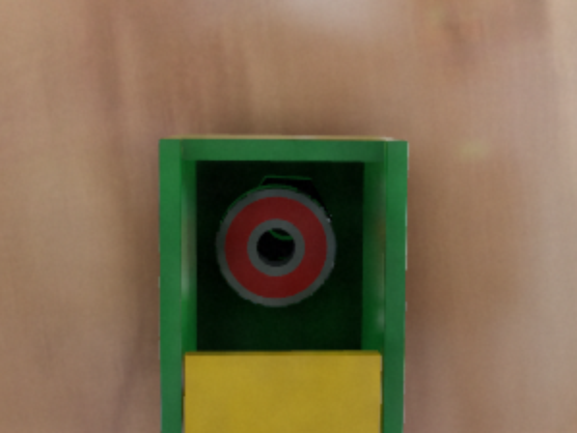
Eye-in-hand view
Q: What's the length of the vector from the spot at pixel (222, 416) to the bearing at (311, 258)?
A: I'd say 1.2 inches.
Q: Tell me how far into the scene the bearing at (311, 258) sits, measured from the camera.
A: Somewhere near 6.7 inches.
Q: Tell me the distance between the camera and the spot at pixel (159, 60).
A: Close to 7.2 inches.
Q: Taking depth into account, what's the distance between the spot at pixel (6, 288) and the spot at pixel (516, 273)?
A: I'd say 3.4 inches.
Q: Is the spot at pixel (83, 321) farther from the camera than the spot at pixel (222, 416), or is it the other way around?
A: The spot at pixel (83, 321), I'd say.
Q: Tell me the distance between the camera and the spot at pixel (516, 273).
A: Maybe 7.3 inches.
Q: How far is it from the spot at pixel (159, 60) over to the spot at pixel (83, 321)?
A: Best guess: 1.8 inches.
